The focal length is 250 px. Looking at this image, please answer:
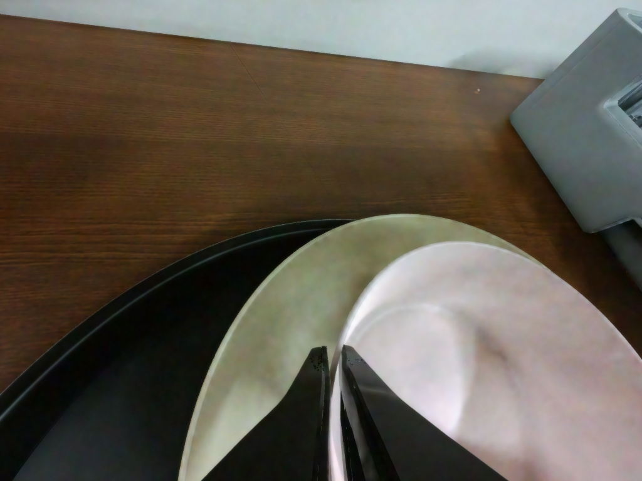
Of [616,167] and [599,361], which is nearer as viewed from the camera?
[599,361]

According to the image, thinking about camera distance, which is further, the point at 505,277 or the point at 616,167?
the point at 616,167

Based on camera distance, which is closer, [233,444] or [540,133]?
[233,444]

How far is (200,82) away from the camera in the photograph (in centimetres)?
23.0

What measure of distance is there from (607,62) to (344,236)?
0.286 m

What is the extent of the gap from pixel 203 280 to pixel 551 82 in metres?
0.368

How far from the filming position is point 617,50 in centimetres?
20.3

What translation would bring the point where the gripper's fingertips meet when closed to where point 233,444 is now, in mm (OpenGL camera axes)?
(-40, -44, -23)

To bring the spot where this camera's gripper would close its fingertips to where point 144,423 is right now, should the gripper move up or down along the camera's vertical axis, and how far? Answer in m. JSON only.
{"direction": "down", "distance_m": 0.046}

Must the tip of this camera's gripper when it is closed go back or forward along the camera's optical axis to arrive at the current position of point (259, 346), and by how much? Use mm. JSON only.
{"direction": "forward", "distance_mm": 40}

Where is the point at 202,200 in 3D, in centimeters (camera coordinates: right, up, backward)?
(-8.5, 2.9, -17.7)

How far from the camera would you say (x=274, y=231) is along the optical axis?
0.486ft

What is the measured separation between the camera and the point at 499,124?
0.286 m

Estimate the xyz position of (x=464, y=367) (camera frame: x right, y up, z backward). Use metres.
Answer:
(0.069, -0.061, -0.119)

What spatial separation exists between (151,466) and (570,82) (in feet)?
1.377

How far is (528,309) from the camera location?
0.108 m

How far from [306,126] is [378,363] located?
0.669 feet

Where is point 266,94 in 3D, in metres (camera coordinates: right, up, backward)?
(-0.053, 0.143, -0.239)

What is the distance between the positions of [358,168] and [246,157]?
0.312 feet

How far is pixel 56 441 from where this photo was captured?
10.8cm

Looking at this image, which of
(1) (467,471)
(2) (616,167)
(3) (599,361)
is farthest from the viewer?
(2) (616,167)

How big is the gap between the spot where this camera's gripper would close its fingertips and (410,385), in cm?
5.4

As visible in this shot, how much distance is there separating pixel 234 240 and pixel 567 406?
6.78 inches

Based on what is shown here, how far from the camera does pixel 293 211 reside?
18.6cm

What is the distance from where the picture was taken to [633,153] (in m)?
0.197

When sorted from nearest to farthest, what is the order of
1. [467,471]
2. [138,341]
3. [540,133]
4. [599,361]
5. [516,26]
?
[467,471] → [599,361] → [138,341] → [540,133] → [516,26]

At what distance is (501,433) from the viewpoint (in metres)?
0.109
